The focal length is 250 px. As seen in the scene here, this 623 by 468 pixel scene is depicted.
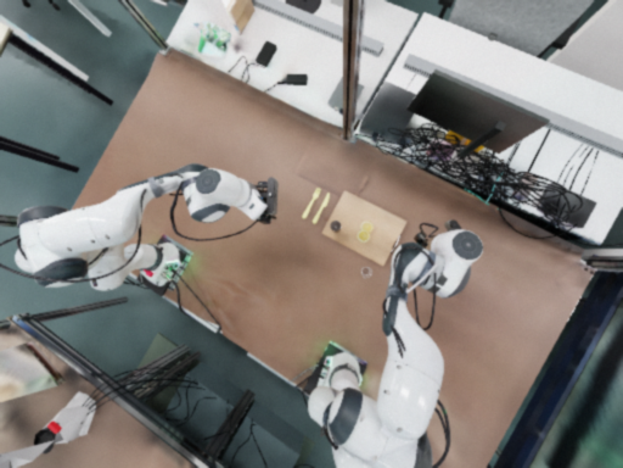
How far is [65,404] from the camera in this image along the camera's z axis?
1.325 m

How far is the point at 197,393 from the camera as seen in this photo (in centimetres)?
176.1

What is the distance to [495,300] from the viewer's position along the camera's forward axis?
1097 millimetres

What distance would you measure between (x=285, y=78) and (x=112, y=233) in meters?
1.145

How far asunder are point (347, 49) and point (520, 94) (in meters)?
1.019

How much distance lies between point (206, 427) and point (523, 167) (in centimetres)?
246.0

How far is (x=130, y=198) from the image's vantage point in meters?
0.646

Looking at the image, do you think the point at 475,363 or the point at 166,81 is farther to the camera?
the point at 166,81

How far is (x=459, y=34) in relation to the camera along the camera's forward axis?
1224 millimetres

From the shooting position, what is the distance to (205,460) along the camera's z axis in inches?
48.61

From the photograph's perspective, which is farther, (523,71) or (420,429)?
(523,71)

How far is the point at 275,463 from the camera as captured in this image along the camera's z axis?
1658 millimetres

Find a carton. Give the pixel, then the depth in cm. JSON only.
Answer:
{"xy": [237, 9], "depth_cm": 126.8}

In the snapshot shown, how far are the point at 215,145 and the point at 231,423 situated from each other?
1694 mm

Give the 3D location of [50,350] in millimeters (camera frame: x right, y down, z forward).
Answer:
(-1446, 644, 1369)

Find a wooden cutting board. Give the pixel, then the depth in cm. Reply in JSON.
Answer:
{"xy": [380, 245], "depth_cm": 116.4}

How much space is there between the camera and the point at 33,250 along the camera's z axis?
603 mm

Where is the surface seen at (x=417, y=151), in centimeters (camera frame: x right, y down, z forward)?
(49.7, -38.3, 115.2)

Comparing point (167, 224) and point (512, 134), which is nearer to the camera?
point (512, 134)
